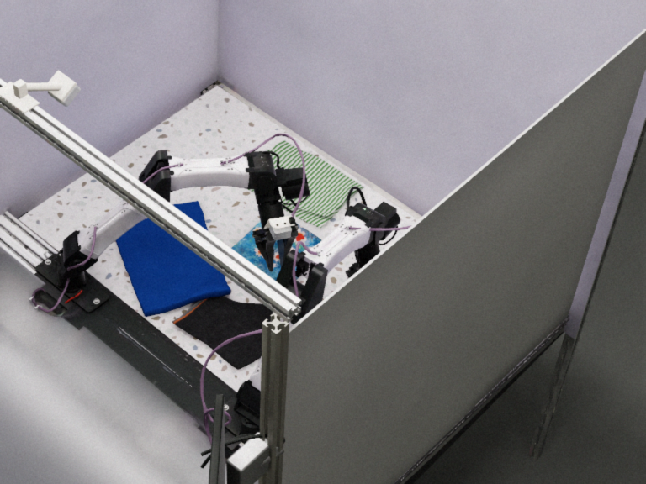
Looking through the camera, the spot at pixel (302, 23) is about 3.4 metres away.
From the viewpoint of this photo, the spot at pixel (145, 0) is 3.3 metres away.
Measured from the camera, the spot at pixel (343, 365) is 2.3 metres away.
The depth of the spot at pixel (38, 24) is 3.1 metres.
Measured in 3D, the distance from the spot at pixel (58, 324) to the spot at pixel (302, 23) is 1.0 metres.
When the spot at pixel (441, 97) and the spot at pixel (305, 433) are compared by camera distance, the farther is the spot at pixel (441, 97).
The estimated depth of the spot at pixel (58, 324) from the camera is 3.2 metres.
